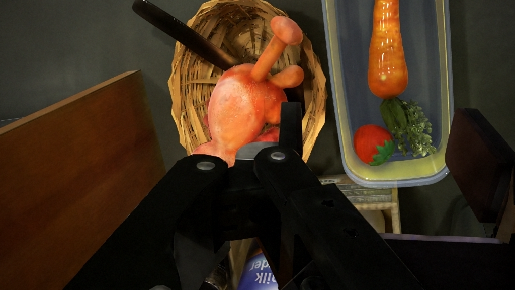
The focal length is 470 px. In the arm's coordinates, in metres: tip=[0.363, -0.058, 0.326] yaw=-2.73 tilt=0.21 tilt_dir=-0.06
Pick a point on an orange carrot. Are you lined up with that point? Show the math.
Orange carrot: pixel (390, 69)
Where the gripper would land: (380, 17)
Gap right in the image ≈ 0.015 m
Gap up in the image ≈ -0.049 m
Image right, in the arm's axes = (cos(yaw), sin(yaw)) = (cos(-2.73), sin(-2.73)) = (-0.916, -0.400)
Image up, in the arm's axes = (-sin(yaw), cos(yaw)) = (0.400, -0.916)
Move = gap right × image right + gap up × image up = 0.015 × (-0.916, -0.400) + (-0.049) × (0.400, -0.916) = (-0.033, 0.039) m
New position = tip + move = (0.363, -0.058) + (-0.033, 0.039) = (0.330, -0.019) m
Length of the move = √((-0.033)² + 0.039²) = 0.051 m
Lined up (within 0.02 m)? 0.051 ≥ 0.02, so no
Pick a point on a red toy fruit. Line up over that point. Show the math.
Red toy fruit: pixel (373, 147)
Where the gripper would land: (380, 17)
Gap right in the image ≈ 0.007 m
Gap up in the image ≈ -0.134 m
Image right, in the arm's axes = (cos(yaw), sin(yaw)) = (cos(-2.73), sin(-2.73)) = (-0.916, -0.400)
Image up, in the arm's axes = (-sin(yaw), cos(yaw)) = (0.400, -0.916)
Move = gap right × image right + gap up × image up = 0.007 × (-0.916, -0.400) + (-0.134) × (0.400, -0.916) = (-0.060, 0.120) m
New position = tip + move = (0.363, -0.058) + (-0.060, 0.120) = (0.303, 0.062) m
Length of the move = √((-0.060)² + 0.120²) = 0.134 m
Lined up to begin with (within 0.02 m)? 0.134 ≥ 0.02, so no
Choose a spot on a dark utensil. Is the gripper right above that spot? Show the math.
Dark utensil: pixel (200, 49)
Where the gripper would land: (380, 17)
Gap right in the image ≈ -0.181 m
Gap up in the image ≈ -0.035 m
Image right, in the arm's axes = (cos(yaw), sin(yaw)) = (cos(-2.73), sin(-2.73)) = (-0.916, -0.400)
Image up, in the arm's axes = (-sin(yaw), cos(yaw)) = (0.400, -0.916)
Move = gap right × image right + gap up × image up = -0.181 × (-0.916, -0.400) + (-0.035) × (0.400, -0.916) = (0.152, 0.104) m
New position = tip + move = (0.363, -0.058) + (0.152, 0.104) = (0.515, 0.046) m
Length of the move = √(0.152² + 0.104²) = 0.184 m
Lined up (within 0.02 m)? 0.184 ≥ 0.02, so no
